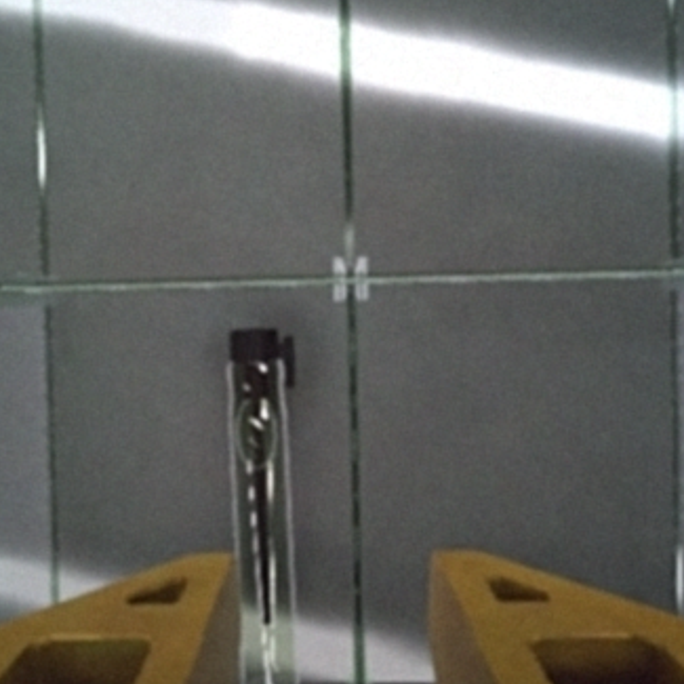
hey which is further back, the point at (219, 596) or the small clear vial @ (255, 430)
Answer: the small clear vial @ (255, 430)
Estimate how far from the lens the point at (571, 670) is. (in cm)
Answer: approximately 7.6 centimetres
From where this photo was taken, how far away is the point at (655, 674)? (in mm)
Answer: approximately 73 millimetres
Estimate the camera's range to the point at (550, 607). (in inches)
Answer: approximately 3.1 inches
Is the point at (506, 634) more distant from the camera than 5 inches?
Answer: no
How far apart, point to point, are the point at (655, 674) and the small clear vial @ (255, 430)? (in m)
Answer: approximately 0.061 metres
